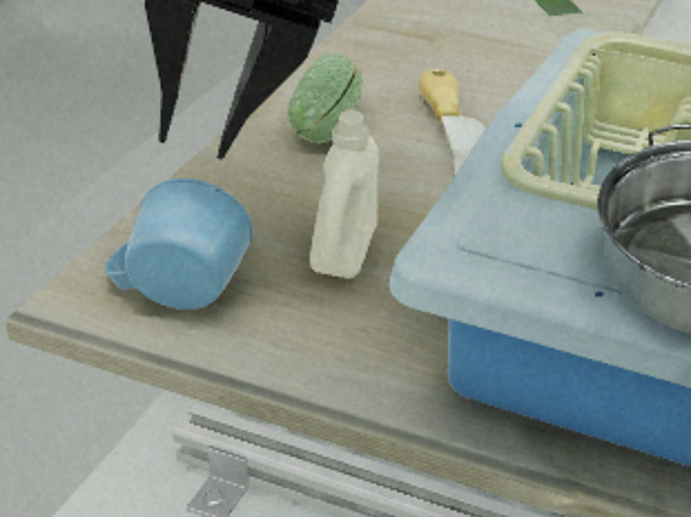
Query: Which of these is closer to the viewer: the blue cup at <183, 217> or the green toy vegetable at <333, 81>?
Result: The blue cup
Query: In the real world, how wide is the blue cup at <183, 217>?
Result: 5.5 centimetres
